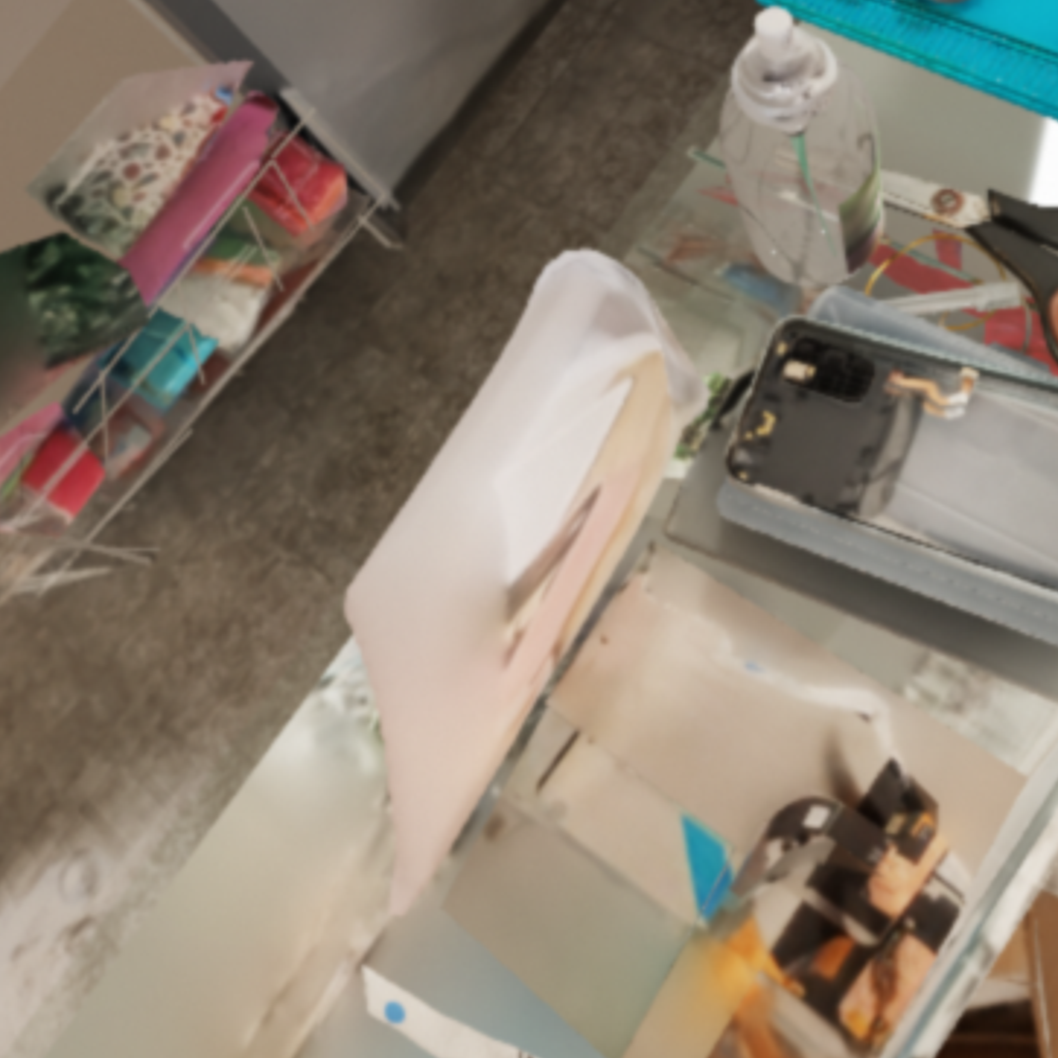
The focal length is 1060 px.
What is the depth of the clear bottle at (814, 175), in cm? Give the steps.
Physical size ≈ 5.7 cm
Opposite edges: (737, 199), (880, 156)
Apparent size = √((880 − 737)² + (199 − 156)²) = 149 px
Depth = focal length × physical size ÷ apparent size = 1060 × 5.7 ÷ 149 = 40.6 cm
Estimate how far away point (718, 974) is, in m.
0.409
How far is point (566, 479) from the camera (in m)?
0.406
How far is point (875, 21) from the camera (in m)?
0.518
